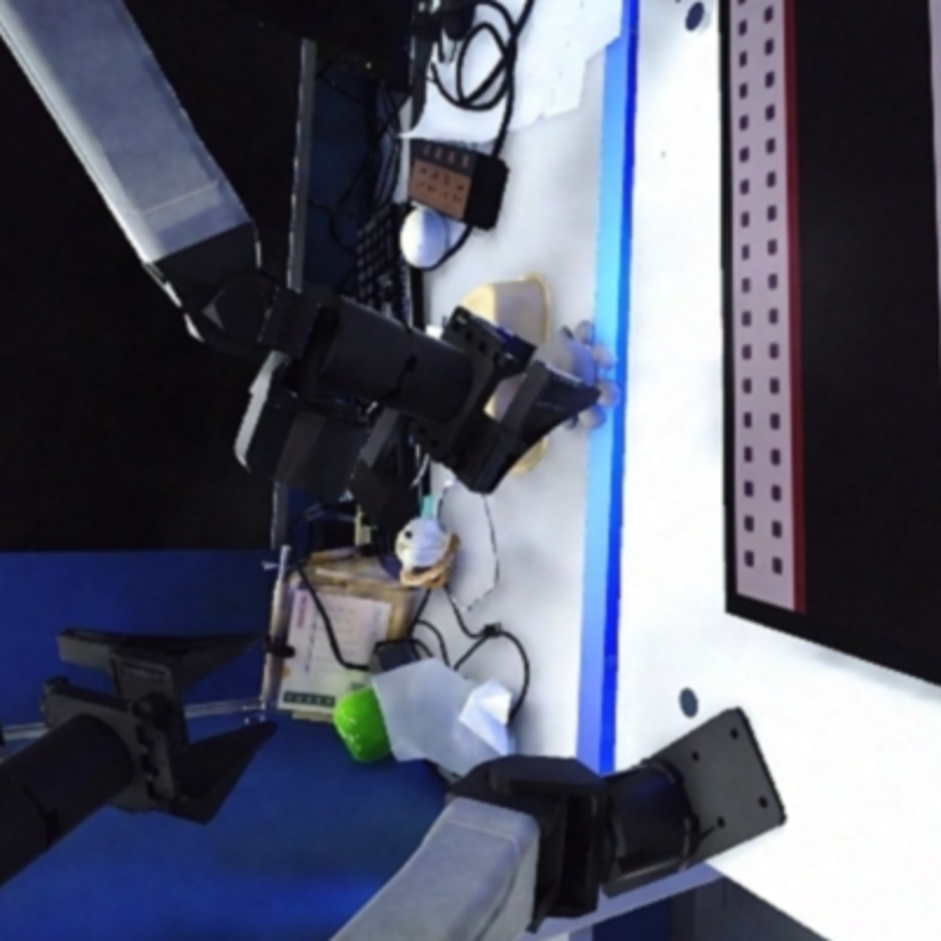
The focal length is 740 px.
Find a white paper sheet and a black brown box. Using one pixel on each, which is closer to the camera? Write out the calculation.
White paper sheet: pixel (593, 19), depth ~ 63.0 cm
Black brown box: pixel (441, 186), depth ~ 79.5 cm
Comparison: 63.0 < 79.5
Closer: white paper sheet
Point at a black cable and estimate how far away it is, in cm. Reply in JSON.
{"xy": [511, 83], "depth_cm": 73.0}
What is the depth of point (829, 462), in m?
0.33
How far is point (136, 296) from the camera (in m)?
0.81
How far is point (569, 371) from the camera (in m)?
0.57
